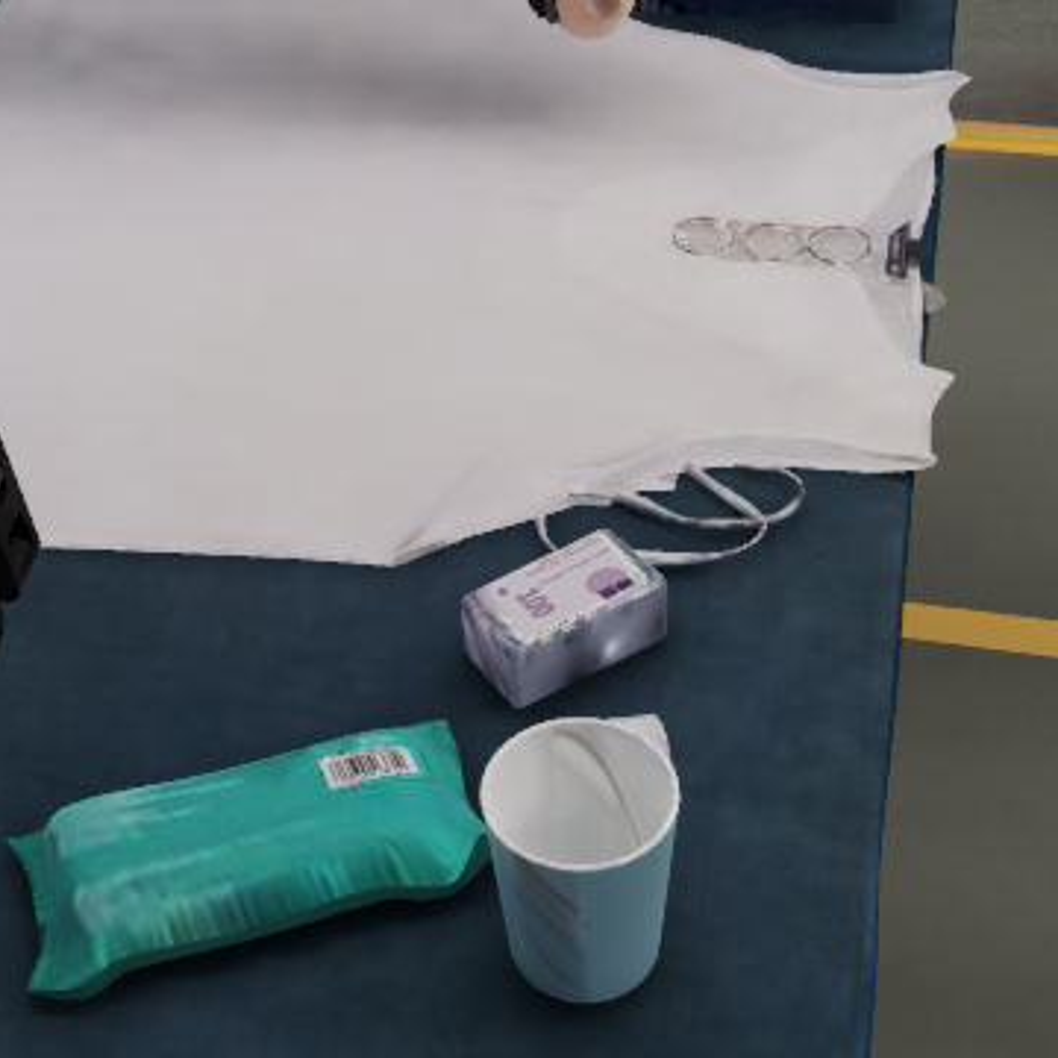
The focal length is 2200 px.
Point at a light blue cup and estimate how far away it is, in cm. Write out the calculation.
Position in the image: (606, 780)
Endpoints: (576, 717), (586, 1001)
Apparent size = √((586 − 576)² + (1001 − 717)²) = 284 px
Physical size ≈ 11.8 cm
Depth = focal length × physical size ÷ apparent size = 2200 × 11.8 ÷ 284 = 91.4 cm
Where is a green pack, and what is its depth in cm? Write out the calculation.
Position in the image: (336, 818)
Endpoints: (35, 913), (464, 792)
Apparent size = √((464 − 35)² + (913 − 792)²) = 446 px
Physical size ≈ 19.4 cm
Depth = focal length × physical size ÷ apparent size = 2200 × 19.4 ÷ 446 = 95.7 cm
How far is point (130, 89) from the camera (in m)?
1.459
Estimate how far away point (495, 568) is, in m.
1.103
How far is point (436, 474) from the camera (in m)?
1.155
